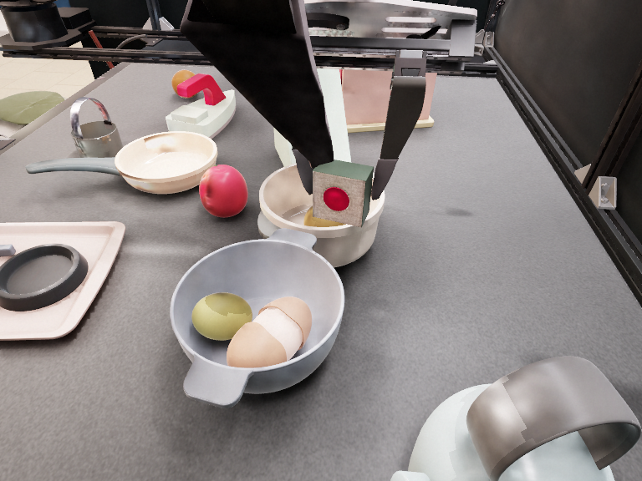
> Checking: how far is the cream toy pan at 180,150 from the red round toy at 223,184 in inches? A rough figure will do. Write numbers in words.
Seven inches
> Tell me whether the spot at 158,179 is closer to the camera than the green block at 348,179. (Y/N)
N
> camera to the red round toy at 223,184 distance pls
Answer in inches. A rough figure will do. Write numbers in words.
Sixteen inches
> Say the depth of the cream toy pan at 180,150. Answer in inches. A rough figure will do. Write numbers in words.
Twenty-one inches
